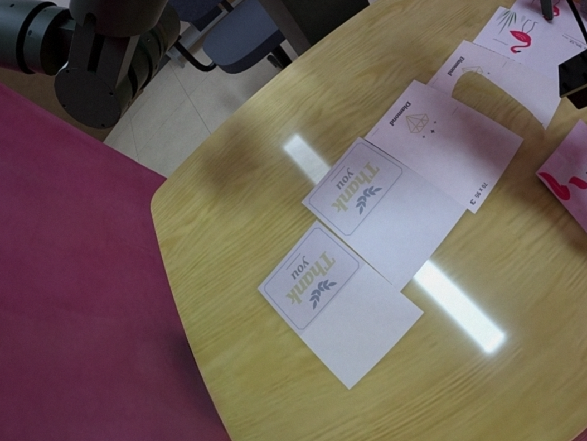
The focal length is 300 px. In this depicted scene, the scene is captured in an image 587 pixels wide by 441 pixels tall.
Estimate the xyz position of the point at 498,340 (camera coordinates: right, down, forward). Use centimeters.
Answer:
(16.5, 10.0, 19.3)

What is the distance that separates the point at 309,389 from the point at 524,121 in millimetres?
337

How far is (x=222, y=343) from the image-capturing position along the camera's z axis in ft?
1.048

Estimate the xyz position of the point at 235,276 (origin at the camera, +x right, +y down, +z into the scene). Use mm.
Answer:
(-66, 64, 338)

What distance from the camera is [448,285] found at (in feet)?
0.750

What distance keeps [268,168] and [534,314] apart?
1.054 ft

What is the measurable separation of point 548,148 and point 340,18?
39.4 centimetres

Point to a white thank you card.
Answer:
(352, 307)

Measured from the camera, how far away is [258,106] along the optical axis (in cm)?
41.0

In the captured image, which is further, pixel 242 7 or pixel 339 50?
pixel 242 7

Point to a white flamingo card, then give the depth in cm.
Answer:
[504,33], 25.5 cm

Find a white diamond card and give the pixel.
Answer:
(521, 80)

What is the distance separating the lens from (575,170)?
188mm

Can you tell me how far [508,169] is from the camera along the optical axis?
0.226 m

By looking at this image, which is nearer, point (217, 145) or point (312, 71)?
point (312, 71)

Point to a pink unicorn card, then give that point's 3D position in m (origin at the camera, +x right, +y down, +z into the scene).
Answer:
[573,186], at (0.251, -0.027, 0.187)

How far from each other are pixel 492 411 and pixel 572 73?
251 mm

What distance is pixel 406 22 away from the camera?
1.090 ft

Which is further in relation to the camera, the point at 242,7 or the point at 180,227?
the point at 242,7

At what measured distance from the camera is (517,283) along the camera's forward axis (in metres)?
0.198

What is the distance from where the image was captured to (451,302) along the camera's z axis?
22.3 centimetres
